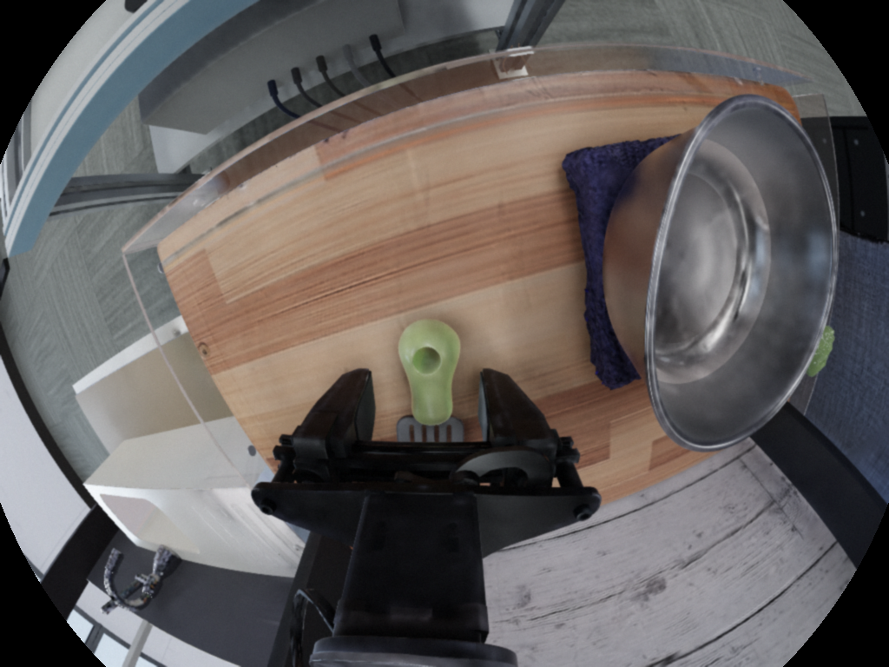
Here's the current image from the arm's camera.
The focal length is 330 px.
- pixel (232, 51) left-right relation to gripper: Left.
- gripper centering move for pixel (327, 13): 5in to the left, then 13in up.
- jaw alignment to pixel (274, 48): 8in to the left, then 12in up.
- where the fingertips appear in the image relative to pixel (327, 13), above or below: Below.
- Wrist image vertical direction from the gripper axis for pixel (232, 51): Up.
